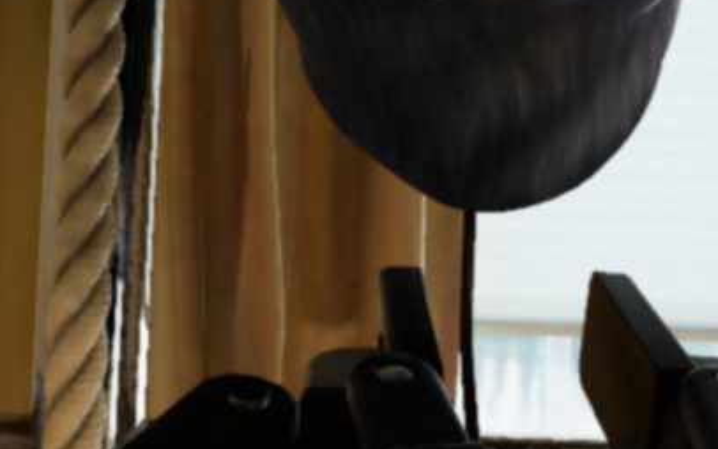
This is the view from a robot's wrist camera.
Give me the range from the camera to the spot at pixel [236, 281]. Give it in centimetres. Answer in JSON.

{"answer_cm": 90.6}

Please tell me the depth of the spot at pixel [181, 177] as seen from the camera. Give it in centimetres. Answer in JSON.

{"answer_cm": 98.3}

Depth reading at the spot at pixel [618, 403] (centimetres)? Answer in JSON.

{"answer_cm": 14.9}

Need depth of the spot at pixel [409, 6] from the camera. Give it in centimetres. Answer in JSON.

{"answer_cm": 14.7}

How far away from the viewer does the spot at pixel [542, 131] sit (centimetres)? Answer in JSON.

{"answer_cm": 15.2}

